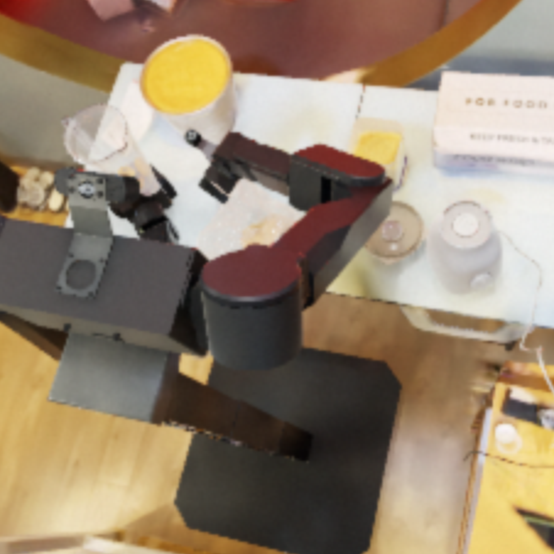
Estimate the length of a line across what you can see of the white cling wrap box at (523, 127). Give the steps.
Real span ≈ 19.5 cm
Edges: (520, 176), (527, 76)
Span in pixels = sqrt((527 - 520)^2 + (176 - 76)^2) = 100 px
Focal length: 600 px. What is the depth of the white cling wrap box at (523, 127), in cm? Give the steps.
Distance = focal length * real span / span in pixels = 600 * 19.5 / 100 = 117.0 cm
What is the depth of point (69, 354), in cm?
81.9
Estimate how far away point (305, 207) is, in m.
1.038
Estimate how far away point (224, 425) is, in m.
1.073
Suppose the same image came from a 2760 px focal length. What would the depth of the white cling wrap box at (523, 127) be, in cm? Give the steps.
Distance = focal length * real span / span in pixels = 2760 * 19.5 / 100 = 538.2 cm
